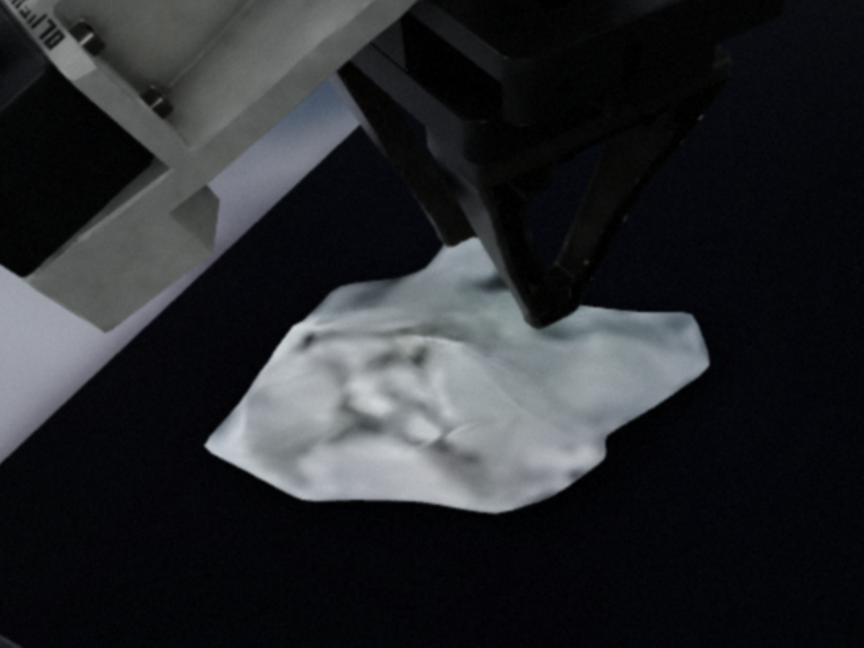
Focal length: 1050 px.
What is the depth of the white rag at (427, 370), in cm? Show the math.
Physical size ~ 14.0 cm
Edge pixels: (269, 360), (680, 388)
Size in the image = sqrt((680 - 269)**2 + (388 - 360)**2) = 412 px
Depth = focal length * physical size / size in the image = 1050 * 14.0 / 412 = 35.7 cm
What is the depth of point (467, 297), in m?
0.38
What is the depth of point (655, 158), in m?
0.23
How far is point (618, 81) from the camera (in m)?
0.18
